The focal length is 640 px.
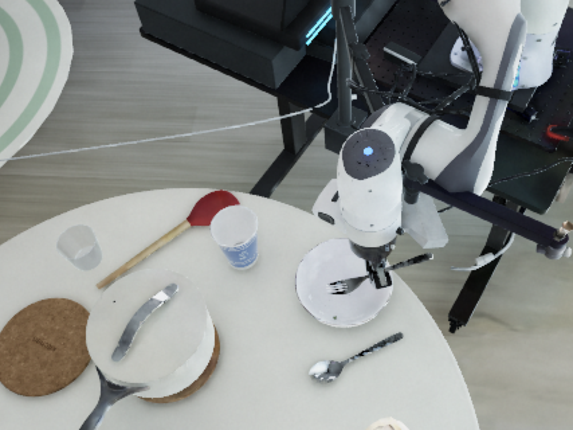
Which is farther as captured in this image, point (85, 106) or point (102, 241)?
point (85, 106)

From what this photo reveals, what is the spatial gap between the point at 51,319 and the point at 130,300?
22.6 centimetres

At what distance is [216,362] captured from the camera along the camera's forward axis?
44.73 inches

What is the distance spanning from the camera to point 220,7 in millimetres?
1461

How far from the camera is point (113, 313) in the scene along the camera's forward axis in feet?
3.528

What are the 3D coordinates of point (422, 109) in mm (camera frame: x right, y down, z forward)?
(188, -146, 875)

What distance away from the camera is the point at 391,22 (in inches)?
61.86

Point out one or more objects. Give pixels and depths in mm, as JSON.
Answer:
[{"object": "round cork trivet", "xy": [54, 328], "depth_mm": 1202}, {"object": "spatula", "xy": [218, 203], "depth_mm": 1320}, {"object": "white cookware", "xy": [167, 329], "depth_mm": 1049}, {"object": "white saucepan", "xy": [106, 401], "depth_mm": 1007}, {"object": "clear glass", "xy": [85, 239], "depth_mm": 1287}, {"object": "silver fork", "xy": [352, 282], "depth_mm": 1112}]

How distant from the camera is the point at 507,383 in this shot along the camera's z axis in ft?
6.038

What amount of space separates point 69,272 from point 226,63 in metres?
0.612

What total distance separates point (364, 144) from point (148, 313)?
18.38 inches

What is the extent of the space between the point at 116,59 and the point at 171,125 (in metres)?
0.466

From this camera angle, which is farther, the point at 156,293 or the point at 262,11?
the point at 262,11

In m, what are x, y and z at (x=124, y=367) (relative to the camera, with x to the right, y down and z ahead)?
(-0.259, 0.243, 1.022)

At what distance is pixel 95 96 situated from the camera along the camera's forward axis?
2601 millimetres

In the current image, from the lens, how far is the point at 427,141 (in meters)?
0.837

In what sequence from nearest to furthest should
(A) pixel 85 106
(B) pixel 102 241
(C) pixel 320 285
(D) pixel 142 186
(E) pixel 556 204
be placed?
(C) pixel 320 285
(B) pixel 102 241
(E) pixel 556 204
(D) pixel 142 186
(A) pixel 85 106

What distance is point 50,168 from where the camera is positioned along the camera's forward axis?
2417mm
